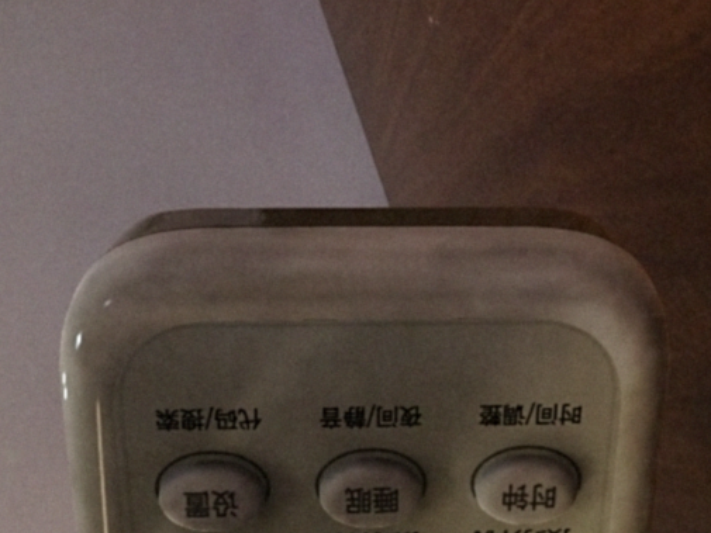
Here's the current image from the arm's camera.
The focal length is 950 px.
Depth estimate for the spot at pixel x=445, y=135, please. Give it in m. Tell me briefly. Looking through the camera, the spot at pixel x=445, y=135 is about 0.46 meters away.
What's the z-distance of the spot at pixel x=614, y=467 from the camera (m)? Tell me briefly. The spot at pixel x=614, y=467 appears at a camera distance of 0.08 meters.
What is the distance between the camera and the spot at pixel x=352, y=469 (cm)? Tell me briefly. The spot at pixel x=352, y=469 appears at a camera distance of 8 centimeters.
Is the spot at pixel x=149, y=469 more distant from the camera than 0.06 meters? yes
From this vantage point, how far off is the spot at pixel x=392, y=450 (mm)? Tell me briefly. From where the picture was taken, the spot at pixel x=392, y=450 is about 76 millimeters away.
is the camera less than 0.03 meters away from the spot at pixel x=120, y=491 no
